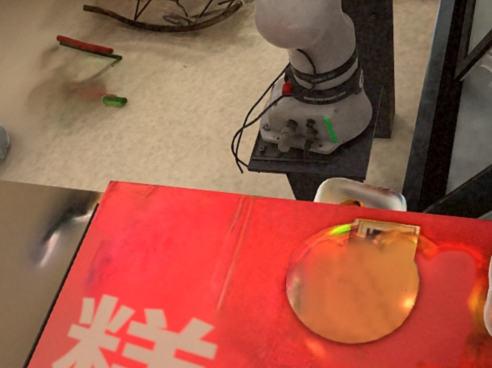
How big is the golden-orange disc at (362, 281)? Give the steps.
Actual span ≈ 16.0 cm
Edges: (285, 281), (419, 281)
Span in pixels = 419 - 285 = 134 px
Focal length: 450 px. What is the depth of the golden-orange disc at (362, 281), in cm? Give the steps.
Depth = focal length * actual span / span in pixels = 450 * 16.0 / 134 = 53.7 cm
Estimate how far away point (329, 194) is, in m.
0.808
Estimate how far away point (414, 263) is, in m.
0.544
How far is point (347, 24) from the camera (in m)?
0.672
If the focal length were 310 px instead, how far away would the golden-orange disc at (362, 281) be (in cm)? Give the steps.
Depth = focal length * actual span / span in pixels = 310 * 16.0 / 134 = 37.0 cm
